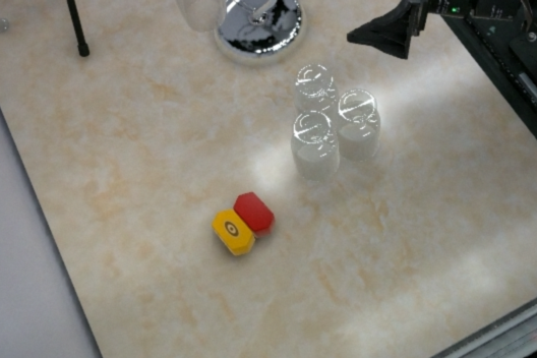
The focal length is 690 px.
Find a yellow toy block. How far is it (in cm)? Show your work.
Location: (233, 239)
Edge pixels: (217, 212), (249, 251)
Apparent size = √((249 − 217)² + (251 − 212)²) = 50 px
Physical size ≈ 7.1 cm
Distance = focal length × physical size ÷ apparent size = 690 × 7.1 ÷ 50 = 98.0 cm
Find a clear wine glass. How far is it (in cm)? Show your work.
Location: (309, 161)
Edge pixels: (291, 147), (338, 144)
Apparent size = √((338 − 291)² + (147 − 144)²) = 47 px
Physical size ≈ 6.7 cm
Distance = focal length × physical size ÷ apparent size = 690 × 6.7 ÷ 47 = 98.4 cm
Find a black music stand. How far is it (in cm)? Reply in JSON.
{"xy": [76, 21], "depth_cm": 112.6}
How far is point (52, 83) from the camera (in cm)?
115.3
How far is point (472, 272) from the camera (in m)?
0.961
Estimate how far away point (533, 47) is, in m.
1.064
